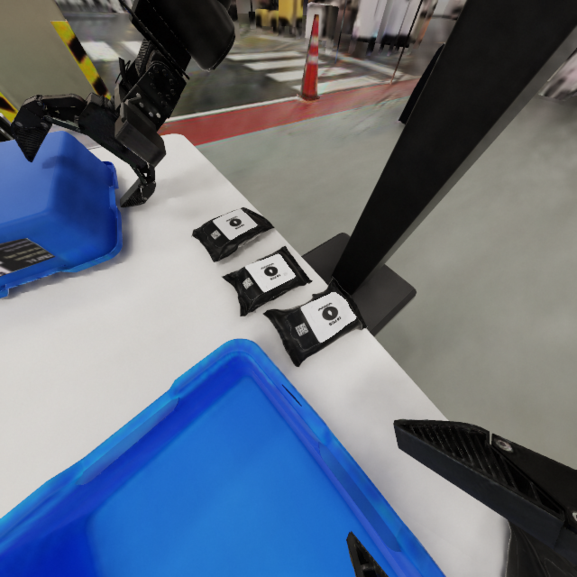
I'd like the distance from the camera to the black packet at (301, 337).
0.227 meters
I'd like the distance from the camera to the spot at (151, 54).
0.224 meters
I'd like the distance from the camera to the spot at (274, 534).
0.161 meters
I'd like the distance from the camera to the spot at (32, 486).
0.169 meters
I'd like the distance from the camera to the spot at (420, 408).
0.218 meters
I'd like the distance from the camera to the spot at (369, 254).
0.639 meters
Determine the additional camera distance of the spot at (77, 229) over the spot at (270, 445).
0.058 meters
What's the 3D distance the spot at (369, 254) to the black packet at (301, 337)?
0.537 meters
